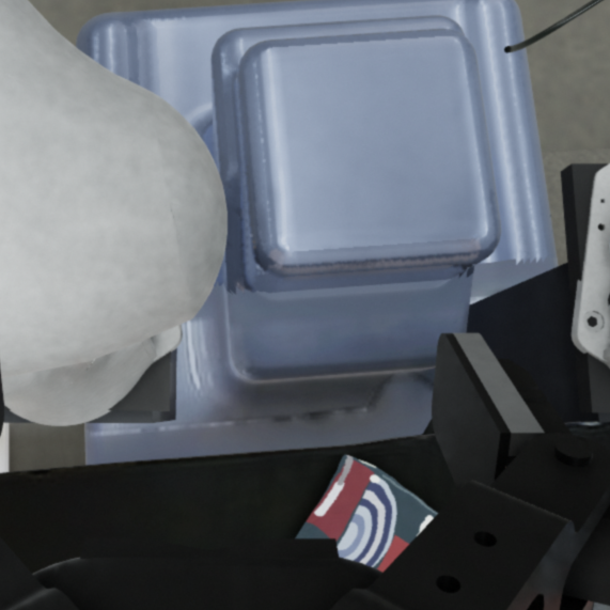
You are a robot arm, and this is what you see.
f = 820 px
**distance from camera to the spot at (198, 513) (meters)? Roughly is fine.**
roughly 0.65 m

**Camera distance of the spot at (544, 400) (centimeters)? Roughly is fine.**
roughly 14 cm

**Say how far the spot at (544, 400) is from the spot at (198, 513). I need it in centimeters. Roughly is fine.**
roughly 54 cm

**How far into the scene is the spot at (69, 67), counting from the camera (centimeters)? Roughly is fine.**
roughly 27 cm

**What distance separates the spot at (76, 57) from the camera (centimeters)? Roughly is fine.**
roughly 28 cm

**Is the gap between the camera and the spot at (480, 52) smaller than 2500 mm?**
yep

